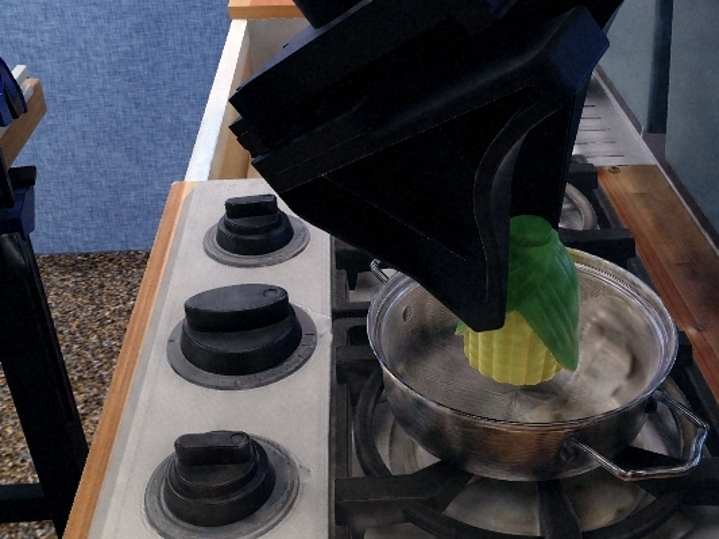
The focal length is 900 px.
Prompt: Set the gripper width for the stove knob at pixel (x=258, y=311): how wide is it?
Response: ~46 mm

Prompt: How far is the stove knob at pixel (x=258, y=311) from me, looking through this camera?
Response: ~344 mm

